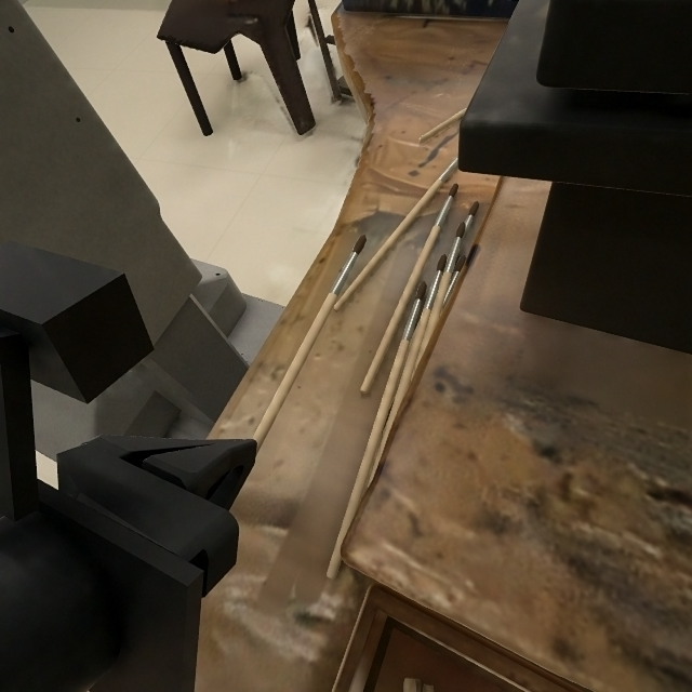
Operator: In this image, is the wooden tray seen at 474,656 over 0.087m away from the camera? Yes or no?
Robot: Yes.
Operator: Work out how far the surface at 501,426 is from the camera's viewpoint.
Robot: About 0.194m.
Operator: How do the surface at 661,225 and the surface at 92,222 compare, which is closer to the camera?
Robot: The surface at 661,225.
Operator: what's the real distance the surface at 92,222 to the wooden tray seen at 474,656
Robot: About 0.486m.
